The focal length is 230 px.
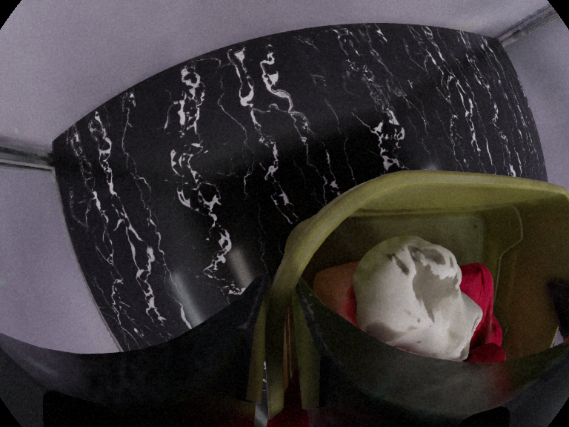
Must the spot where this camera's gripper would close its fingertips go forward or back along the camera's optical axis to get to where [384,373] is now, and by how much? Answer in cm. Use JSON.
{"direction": "back", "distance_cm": 8.4}

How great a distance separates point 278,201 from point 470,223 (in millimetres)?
301

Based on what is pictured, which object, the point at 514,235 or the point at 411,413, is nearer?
the point at 411,413

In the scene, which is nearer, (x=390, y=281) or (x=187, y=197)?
(x=390, y=281)

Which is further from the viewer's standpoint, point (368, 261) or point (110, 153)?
point (110, 153)

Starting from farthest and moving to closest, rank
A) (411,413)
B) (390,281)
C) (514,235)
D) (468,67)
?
(468,67)
(514,235)
(390,281)
(411,413)

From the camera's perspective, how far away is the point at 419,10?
11.06 inches

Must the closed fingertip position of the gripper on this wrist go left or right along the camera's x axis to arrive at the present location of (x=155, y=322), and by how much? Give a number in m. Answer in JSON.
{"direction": "left", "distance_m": 0.185}

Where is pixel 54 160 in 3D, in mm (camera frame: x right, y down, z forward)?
(-380, -87, 244)

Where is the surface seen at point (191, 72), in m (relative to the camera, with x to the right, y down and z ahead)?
(-0.129, -0.196, 0.266)

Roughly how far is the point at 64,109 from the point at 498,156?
2.591ft

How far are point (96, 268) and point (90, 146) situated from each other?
0.600ft

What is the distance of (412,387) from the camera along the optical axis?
0.065ft

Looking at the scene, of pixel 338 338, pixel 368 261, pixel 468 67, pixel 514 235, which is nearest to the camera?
pixel 338 338

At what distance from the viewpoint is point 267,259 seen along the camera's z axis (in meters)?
0.289

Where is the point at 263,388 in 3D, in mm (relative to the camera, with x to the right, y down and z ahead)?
(-34, 279, 298)

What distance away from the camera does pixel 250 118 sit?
27.8 cm

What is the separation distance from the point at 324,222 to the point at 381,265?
0.249ft

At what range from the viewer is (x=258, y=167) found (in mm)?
283

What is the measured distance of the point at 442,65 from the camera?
0.308 m

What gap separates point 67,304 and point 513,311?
2.331 ft

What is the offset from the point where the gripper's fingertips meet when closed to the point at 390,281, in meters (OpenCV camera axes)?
(0.068, 0.013, 0.019)

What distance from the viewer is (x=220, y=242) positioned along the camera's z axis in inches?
11.10

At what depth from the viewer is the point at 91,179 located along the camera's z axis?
256 mm

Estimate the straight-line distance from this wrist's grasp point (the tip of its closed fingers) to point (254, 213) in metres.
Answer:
0.179

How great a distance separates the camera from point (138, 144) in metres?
0.263

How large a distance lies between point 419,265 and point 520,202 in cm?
22.9
